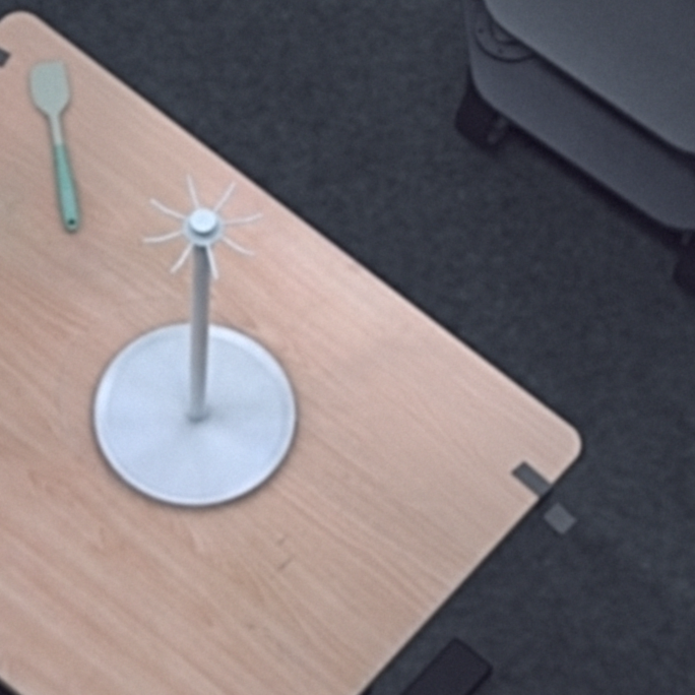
Q1. how far is it the white hook stand at x=229, y=395 to the green handled spatula at x=51, y=73
Options: 0.23 m | 0.43 m
A1. 0.43 m

Q2. For the white hook stand at x=229, y=395 and the spot at x=456, y=302, whose distance to the camera is larger?
Options: the spot at x=456, y=302 | the white hook stand at x=229, y=395
A2. the spot at x=456, y=302

Q3. The green handled spatula at x=51, y=73 is how far from the camera?
Options: 7.95 m | 4.71 m
A3. 4.71 m

Q4. depth of the spot at x=224, y=47
Options: 24.86 m | 5.45 m | 11.64 m
A4. 5.45 m

Q5. i need the depth for the spot at x=253, y=516
Options: 7.75 m | 4.49 m
A5. 4.49 m

Q6. Estimate, in the real 3D scene, the distance from the spot at x=224, y=47 to the spot at x=482, y=686.
Options: 0.91 m | 0.30 m | 0.63 m | 0.44 m
A6. 0.91 m

Q7. Could you work out the distance between the spot at x=188, y=447 and the spot at x=643, y=195?
Options: 1.59 m | 0.83 m
A7. 0.83 m

